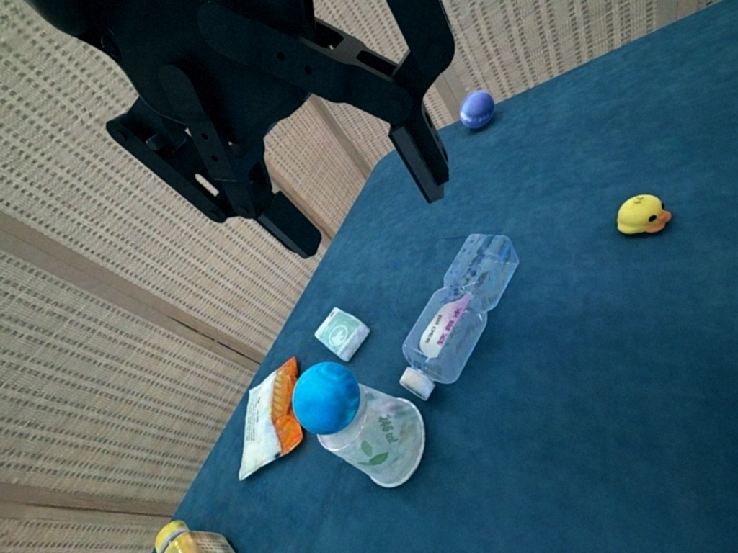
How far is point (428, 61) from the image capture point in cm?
8.8

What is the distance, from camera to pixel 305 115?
1085mm

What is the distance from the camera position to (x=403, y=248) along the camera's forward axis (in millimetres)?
454

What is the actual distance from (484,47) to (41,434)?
154.6 cm

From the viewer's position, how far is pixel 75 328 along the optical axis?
27.14 inches

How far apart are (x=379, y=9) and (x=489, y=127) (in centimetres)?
62.4

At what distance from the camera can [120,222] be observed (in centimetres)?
69.9

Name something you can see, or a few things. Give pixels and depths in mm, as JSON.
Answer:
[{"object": "yellow duck", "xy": [652, 218], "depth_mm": 238}, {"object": "shiny purple-blue ball", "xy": [475, 102], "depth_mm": 508}, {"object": "clear water bottle", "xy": [465, 305], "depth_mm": 259}, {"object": "blue ball", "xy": [338, 401], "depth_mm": 195}]

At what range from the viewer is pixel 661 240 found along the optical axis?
0.242 m

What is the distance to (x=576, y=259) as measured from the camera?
276 millimetres

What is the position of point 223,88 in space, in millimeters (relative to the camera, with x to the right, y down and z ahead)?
(-54, -69, 104)

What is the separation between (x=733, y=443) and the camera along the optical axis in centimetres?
15.8

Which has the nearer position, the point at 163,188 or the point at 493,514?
the point at 493,514

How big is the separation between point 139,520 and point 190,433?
0.247 metres

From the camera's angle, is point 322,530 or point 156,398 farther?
point 156,398

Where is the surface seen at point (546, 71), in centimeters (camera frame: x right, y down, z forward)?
(52.8, -61.0, 83.7)

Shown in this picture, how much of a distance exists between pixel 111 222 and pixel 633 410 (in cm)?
97.7

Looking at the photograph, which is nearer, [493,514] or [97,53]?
[493,514]
